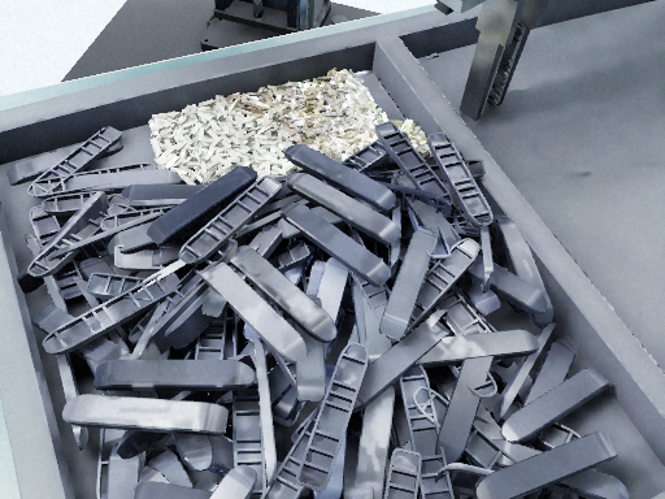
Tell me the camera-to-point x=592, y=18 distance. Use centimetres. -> 47.1 centimeters
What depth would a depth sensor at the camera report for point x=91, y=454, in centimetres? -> 27.6 centimeters
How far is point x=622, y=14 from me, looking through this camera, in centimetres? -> 47.6 centimeters
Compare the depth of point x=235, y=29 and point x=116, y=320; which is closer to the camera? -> point x=116, y=320
